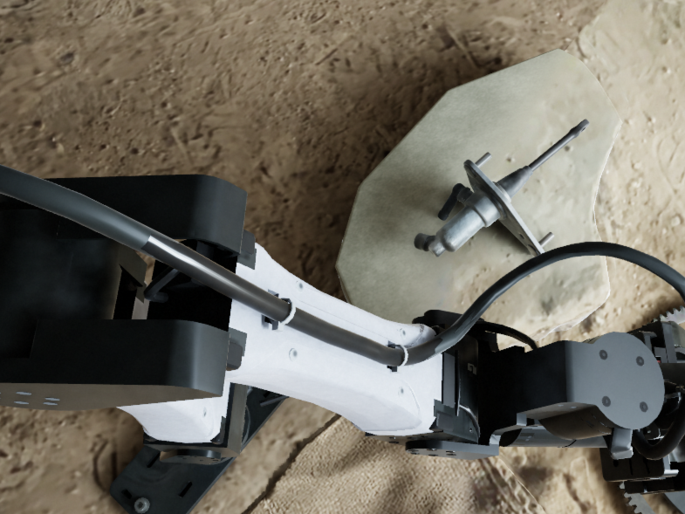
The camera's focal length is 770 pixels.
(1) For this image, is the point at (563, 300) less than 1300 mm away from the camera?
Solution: yes
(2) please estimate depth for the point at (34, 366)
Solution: 310 mm
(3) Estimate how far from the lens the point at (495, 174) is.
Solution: 730 mm
